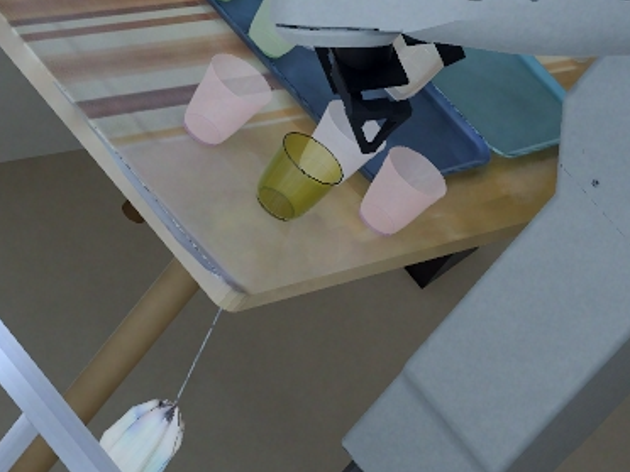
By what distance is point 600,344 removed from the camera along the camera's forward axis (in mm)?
2911

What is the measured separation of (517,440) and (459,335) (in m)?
0.122

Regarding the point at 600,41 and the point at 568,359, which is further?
the point at 568,359

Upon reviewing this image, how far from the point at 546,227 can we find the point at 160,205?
0.384 meters

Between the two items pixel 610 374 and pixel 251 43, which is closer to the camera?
pixel 610 374

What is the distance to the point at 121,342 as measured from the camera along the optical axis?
302.0 cm

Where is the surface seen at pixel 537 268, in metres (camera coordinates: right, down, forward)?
(0.222, 0.032, 2.940)

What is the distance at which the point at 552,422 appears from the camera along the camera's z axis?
2.965 meters

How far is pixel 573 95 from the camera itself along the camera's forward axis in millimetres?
2893

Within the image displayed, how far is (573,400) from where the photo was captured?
2948mm

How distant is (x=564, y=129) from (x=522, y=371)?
0.252 metres

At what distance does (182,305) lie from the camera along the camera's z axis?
9.814 ft

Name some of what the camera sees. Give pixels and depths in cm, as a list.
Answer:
- olive yellow cup (307, 173): 301.9 cm
- pink plastic cup (234, 97): 296.0 cm

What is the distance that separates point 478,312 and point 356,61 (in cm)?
28.2

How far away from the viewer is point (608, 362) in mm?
2923

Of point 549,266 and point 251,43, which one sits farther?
point 251,43

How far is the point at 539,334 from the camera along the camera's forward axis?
294.9cm

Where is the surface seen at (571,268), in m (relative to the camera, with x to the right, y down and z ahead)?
(0.254, 0.032, 2.919)
